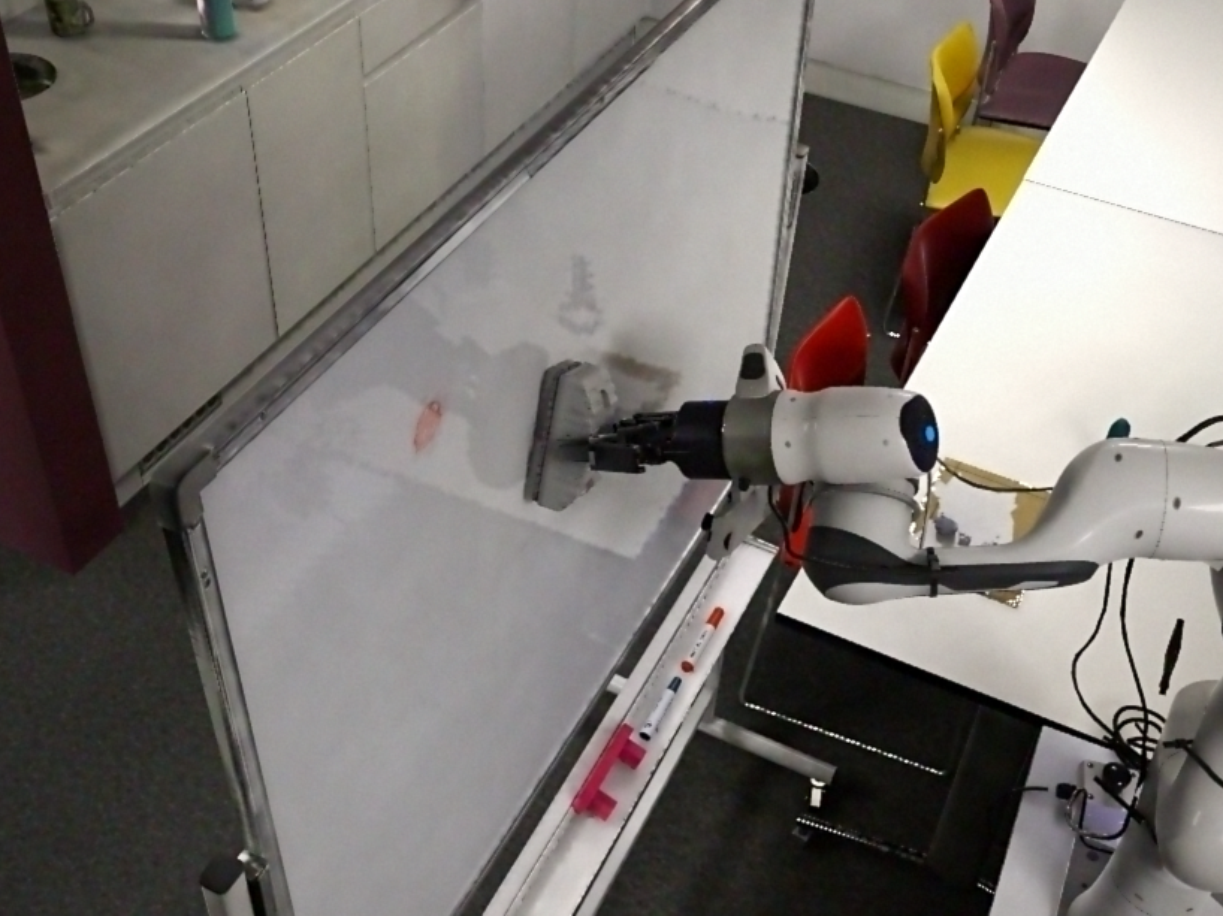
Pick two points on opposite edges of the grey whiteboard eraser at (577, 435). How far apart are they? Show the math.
Actual size ≈ 14.5 cm
Opposite edges: (564, 509), (590, 363)
Size in pixels = √((590 - 564)² + (509 - 363)²) = 148 px
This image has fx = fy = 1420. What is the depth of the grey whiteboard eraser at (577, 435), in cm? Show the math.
Depth = focal length · actual size / size in pixels = 1420 · 14.5 / 148 = 139.1 cm
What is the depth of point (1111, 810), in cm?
187.0
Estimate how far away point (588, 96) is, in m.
1.270
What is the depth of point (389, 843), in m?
1.393
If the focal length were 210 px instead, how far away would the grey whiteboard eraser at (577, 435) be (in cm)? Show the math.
Depth = focal length · actual size / size in pixels = 210 · 14.5 / 148 = 20.6 cm
